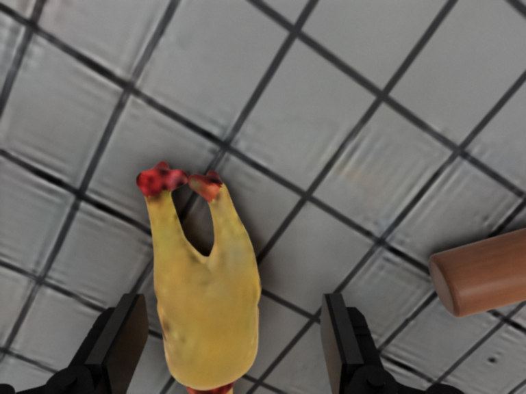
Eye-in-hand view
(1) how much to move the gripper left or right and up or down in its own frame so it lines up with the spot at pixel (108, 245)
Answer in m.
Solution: Left by 0.053 metres, up by 0.021 metres.
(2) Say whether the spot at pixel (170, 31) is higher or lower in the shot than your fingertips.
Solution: Higher.
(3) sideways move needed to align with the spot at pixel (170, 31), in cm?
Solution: Left by 2.0 centimetres.
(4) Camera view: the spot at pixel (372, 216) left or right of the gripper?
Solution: Right.
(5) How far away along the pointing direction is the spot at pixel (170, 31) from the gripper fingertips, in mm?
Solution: 17 millimetres.
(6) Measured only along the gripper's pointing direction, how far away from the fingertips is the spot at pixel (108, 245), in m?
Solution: 0.016 metres.
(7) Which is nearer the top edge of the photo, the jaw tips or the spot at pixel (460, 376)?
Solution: The jaw tips.
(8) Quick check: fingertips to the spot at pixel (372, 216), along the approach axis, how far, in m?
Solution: 0.018 metres.
